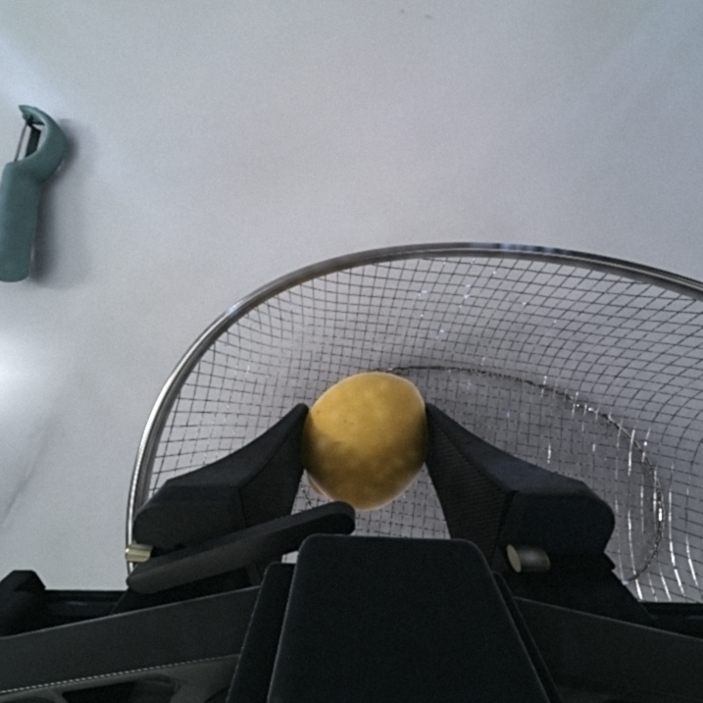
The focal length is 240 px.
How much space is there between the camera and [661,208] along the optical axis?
0.182 meters

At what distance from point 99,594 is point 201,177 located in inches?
10.14

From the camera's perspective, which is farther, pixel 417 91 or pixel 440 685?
pixel 417 91

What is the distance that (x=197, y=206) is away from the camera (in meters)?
0.197

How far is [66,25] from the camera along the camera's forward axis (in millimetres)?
246

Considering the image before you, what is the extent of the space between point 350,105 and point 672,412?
329 millimetres

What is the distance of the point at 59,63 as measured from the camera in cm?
23.6

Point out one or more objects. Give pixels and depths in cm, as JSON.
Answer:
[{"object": "teal peeler", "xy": [2, 239], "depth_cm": 17.3}, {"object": "silver wire mesh basket", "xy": [328, 265], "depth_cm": 10.7}, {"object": "yellow lemon", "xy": [345, 435], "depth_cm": 9.2}]

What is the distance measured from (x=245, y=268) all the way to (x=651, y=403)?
292 mm

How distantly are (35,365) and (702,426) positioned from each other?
454 mm

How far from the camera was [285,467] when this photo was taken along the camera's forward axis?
87mm

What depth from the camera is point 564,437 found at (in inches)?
5.97

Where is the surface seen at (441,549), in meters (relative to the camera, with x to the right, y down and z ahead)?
(0.010, 0.023, 0.027)

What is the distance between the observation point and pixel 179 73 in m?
0.228

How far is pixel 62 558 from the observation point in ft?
0.483

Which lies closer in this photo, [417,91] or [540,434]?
[540,434]

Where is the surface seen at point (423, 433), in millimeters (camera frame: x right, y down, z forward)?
(30, 35, 100)

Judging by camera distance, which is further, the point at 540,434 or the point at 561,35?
the point at 561,35
